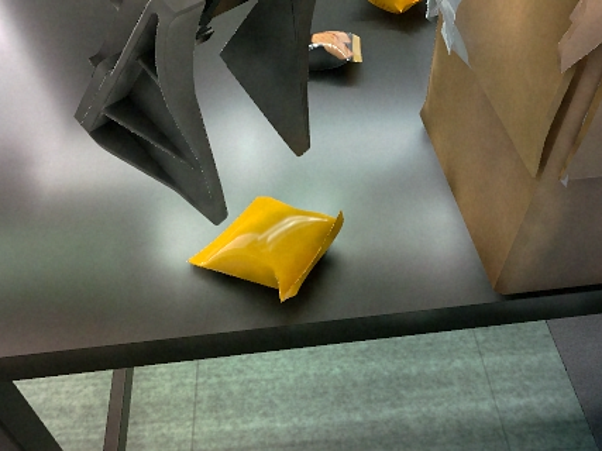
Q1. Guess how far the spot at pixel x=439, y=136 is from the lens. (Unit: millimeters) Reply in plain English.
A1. The spot at pixel x=439, y=136 sits 425 mm from the camera.

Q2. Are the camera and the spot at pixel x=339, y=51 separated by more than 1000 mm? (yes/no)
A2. no

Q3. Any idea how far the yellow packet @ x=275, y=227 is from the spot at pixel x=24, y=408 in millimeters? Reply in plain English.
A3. The estimated distance from the spot at pixel x=24, y=408 to the yellow packet @ x=275, y=227 is 307 mm.

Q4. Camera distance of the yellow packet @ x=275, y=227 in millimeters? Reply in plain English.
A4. The scene depth at the yellow packet @ x=275, y=227 is 357 mm.

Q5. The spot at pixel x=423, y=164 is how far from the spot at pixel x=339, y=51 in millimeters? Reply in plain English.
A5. Measured in 3D, the distance from the spot at pixel x=339, y=51 to the spot at pixel x=423, y=164 is 139 mm.

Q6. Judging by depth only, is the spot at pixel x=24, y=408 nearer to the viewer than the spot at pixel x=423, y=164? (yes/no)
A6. no

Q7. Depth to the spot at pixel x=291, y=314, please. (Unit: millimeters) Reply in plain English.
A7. Along the camera's viewing axis, the spot at pixel x=291, y=314 is 345 mm out.

